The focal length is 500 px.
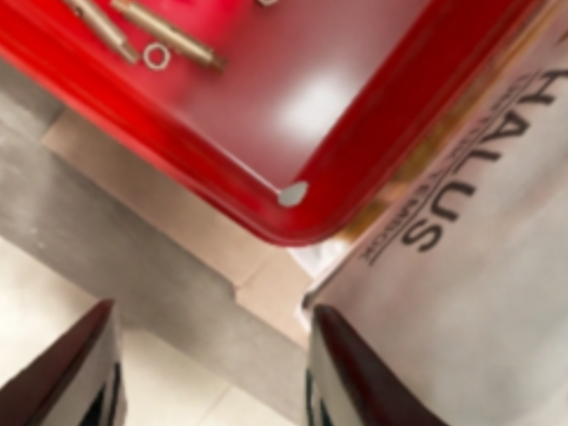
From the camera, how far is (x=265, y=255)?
38.8cm

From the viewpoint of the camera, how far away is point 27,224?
334 mm

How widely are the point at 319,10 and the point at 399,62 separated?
0.05m

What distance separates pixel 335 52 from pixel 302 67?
0.02 metres

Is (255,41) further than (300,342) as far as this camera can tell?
No

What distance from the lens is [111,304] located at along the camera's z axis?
0.302 feet

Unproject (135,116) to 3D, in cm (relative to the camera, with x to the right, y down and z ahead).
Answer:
(-6.8, -4.4, 21.8)

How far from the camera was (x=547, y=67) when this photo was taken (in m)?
0.17

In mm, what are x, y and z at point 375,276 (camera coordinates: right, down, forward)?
(29, 21, 171)

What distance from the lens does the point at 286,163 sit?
0.881 ft

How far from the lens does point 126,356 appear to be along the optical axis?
46.3 cm

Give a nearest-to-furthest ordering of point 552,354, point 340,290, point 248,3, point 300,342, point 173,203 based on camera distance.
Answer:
point 552,354 → point 340,290 → point 248,3 → point 173,203 → point 300,342

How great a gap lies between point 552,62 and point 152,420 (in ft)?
1.51

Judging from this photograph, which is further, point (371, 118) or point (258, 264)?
point (258, 264)

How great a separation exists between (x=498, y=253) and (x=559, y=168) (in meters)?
0.03

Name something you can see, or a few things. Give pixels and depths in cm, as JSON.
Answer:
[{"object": "loose bolt", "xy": [93, 22], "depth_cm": 21.6}, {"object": "red tray", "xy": [357, 20], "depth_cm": 26.1}]

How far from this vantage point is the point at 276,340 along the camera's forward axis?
415mm

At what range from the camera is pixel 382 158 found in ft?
0.79
